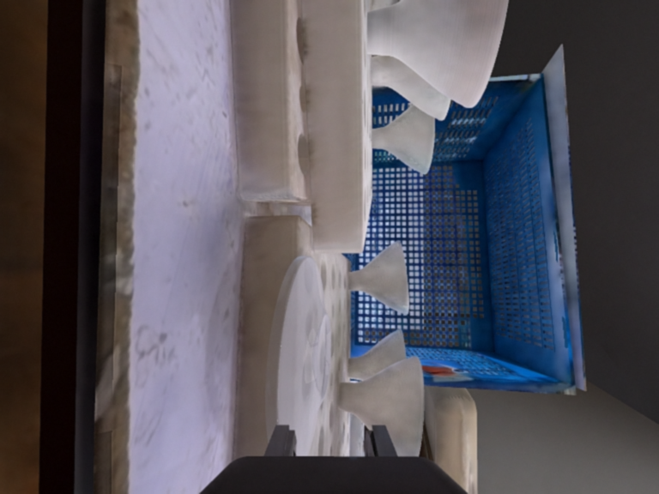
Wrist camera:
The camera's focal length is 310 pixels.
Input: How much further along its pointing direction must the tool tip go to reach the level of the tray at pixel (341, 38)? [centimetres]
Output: 9.7 centimetres
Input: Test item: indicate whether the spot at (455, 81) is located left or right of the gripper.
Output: right
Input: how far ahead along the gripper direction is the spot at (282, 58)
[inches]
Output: 3.1 inches
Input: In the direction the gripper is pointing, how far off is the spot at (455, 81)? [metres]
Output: 0.148 metres
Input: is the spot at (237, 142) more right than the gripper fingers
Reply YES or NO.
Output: NO
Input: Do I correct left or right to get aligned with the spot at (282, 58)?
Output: left
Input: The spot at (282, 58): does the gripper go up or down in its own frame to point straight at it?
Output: up
